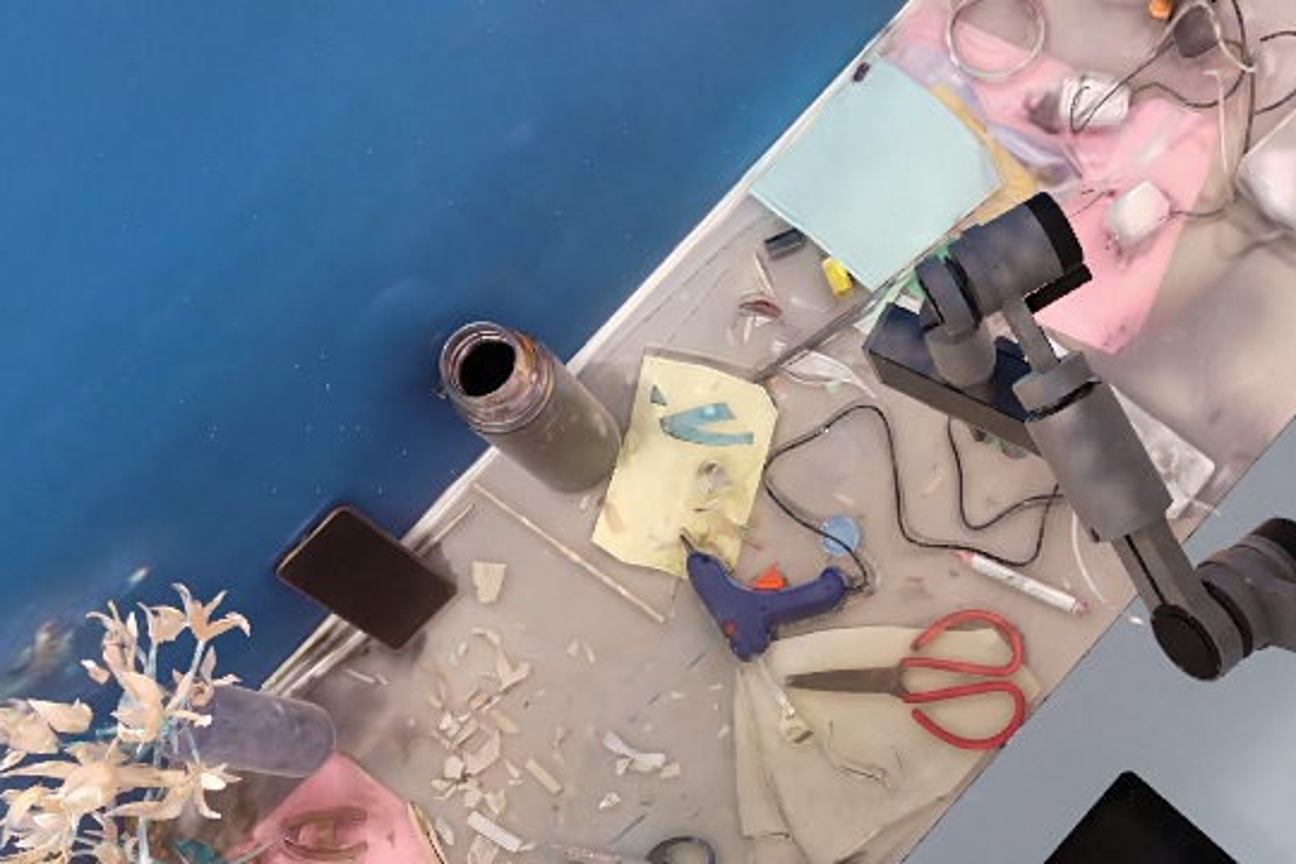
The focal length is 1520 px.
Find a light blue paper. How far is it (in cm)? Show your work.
Position in the image: (872, 157)
Edge pixels: (820, 245), (945, 108)
Size in the image = sqrt((945 - 820)^2 + (245 - 108)^2) = 185 px
Real size: about 17.1 cm
Depth = focal length * real size / size in the image = 1520 * 17.1 / 185 = 140.5 cm
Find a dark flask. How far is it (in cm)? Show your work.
Position in the image: (567, 459)
Edge pixels: (493, 446), (566, 368)
Size in the image = sqrt((566 - 493)^2 + (446 - 368)^2) = 107 px
Real size: about 8.3 cm
Depth = focal length * real size / size in the image = 1520 * 8.3 / 107 = 117.9 cm
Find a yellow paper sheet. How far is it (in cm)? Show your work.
Position in the image: (644, 469)
Edge pixels: (660, 568), (717, 369)
Size in the image = sqrt((717 - 660)^2 + (568 - 369)^2) = 207 px
Real size: about 18.1 cm
Depth = focal length * real size / size in the image = 1520 * 18.1 / 207 = 132.9 cm
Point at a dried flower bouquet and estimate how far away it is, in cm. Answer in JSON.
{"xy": [145, 702], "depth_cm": 96.3}
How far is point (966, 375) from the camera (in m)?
1.062
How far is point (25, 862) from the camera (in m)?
0.977
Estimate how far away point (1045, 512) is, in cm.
126.3
